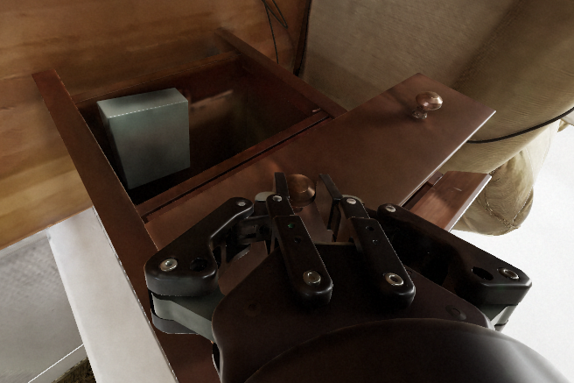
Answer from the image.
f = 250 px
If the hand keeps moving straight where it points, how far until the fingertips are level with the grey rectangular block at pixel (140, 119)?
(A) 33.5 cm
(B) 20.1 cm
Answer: (A)
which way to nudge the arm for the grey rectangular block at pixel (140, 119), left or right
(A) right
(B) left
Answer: (B)
